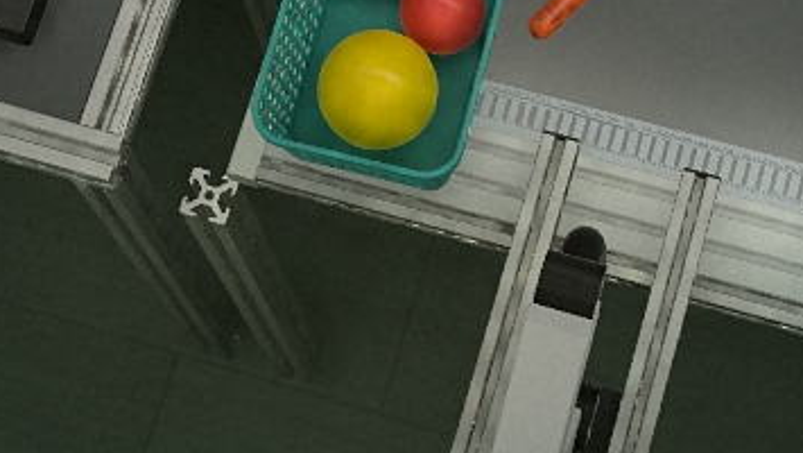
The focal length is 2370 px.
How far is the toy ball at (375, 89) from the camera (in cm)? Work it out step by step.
Actual size ≈ 9.6 cm
Endpoints: (316, 89), (438, 89)
Apparent size = 438 - 316 = 122 px
Depth = focal length × actual size / apparent size = 2370 × 9.6 / 122 = 186.5 cm
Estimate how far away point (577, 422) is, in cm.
169.2
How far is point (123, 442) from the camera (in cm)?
261.4
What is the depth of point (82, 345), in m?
2.655
